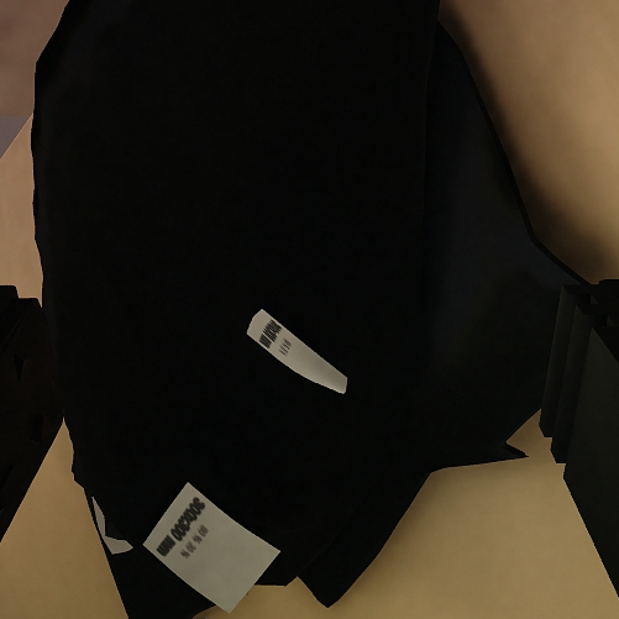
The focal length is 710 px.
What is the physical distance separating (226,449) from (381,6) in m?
0.152

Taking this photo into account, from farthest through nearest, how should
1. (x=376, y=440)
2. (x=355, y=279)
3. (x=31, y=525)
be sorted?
(x=31, y=525) > (x=376, y=440) > (x=355, y=279)

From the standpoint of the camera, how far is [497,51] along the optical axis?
24.5 cm

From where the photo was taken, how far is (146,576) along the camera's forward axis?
393 millimetres

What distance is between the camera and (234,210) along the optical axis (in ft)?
0.785

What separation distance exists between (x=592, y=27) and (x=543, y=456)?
0.143m

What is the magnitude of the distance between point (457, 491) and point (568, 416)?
221mm

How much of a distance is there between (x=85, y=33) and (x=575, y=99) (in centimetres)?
16.9

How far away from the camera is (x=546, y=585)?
0.255 metres

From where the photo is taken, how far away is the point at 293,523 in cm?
24.9

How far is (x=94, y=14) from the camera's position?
0.824ft

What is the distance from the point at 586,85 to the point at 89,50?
168mm

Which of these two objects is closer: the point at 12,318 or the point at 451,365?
the point at 12,318

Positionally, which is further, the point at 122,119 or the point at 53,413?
the point at 122,119

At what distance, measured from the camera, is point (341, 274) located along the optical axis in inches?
9.24

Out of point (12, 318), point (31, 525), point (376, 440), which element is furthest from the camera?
point (31, 525)

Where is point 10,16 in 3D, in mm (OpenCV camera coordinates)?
(-218, -214, 517)

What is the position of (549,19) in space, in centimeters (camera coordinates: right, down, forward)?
(7.9, -9.5, 23.2)

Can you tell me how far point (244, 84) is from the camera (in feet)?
0.756

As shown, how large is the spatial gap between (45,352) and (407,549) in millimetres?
253

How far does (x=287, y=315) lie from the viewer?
0.238 meters

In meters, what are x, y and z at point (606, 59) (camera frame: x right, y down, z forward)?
(0.093, -0.078, 0.223)

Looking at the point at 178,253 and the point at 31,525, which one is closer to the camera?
the point at 178,253
